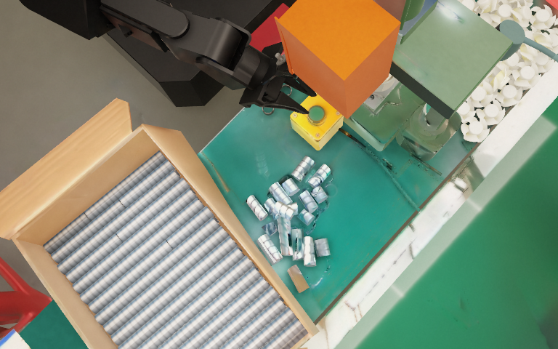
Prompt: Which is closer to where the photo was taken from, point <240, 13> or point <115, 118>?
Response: Point <115, 118> is nearer the lens.

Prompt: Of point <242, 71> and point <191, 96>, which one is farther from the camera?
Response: Probably point <191, 96>.

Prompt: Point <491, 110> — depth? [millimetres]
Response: 1027 millimetres.

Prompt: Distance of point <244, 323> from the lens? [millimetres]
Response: Point <244, 323> sits about 959 millimetres away.

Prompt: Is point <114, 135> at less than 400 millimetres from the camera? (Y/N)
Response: N

